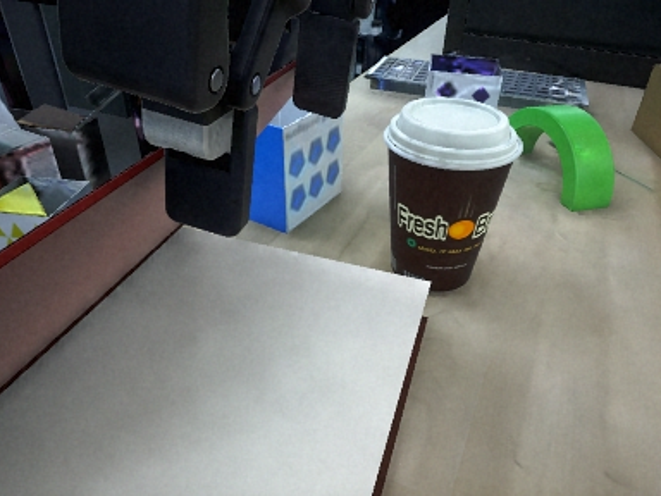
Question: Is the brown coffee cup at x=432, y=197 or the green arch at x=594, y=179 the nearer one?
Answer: I'd say the brown coffee cup.

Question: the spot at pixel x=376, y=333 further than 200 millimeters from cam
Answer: Yes

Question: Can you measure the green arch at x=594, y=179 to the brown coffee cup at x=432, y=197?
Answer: The distance is about 229 millimeters.

